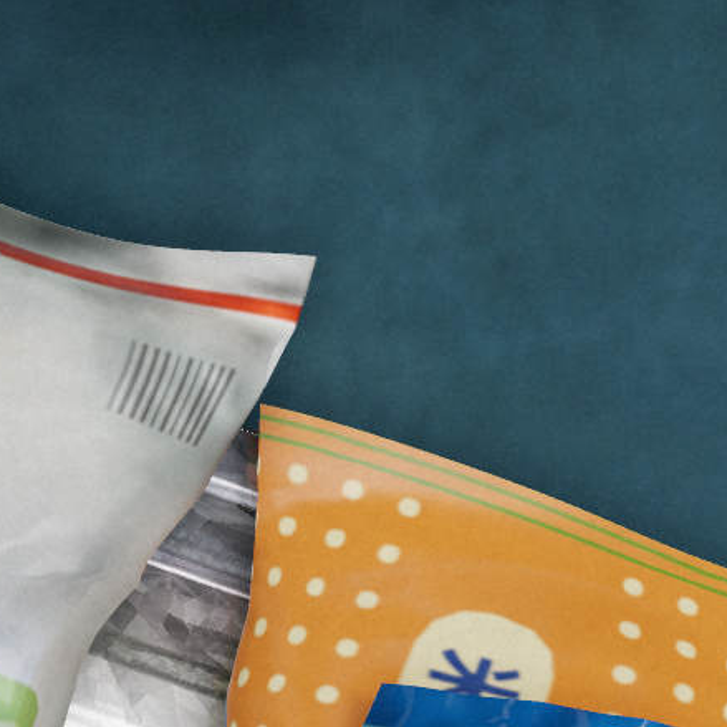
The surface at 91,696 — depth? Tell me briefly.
It's about 436 mm away.

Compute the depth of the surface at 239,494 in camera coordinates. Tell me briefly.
The surface at 239,494 sits about 436 mm away.

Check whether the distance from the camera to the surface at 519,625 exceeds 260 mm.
Yes.

